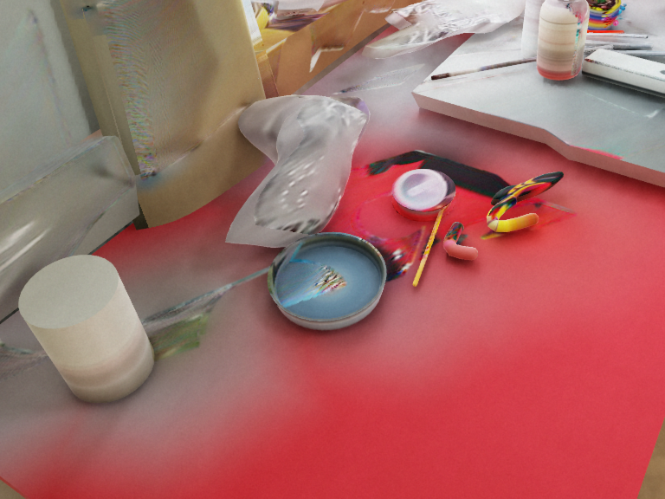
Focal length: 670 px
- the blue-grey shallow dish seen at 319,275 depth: 0.854 m
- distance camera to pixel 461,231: 0.878 m
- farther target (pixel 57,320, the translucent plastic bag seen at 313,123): the translucent plastic bag seen at 313,123
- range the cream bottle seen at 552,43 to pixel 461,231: 0.364 m
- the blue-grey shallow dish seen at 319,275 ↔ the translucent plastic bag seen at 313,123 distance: 0.204 m
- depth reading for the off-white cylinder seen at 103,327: 0.686 m
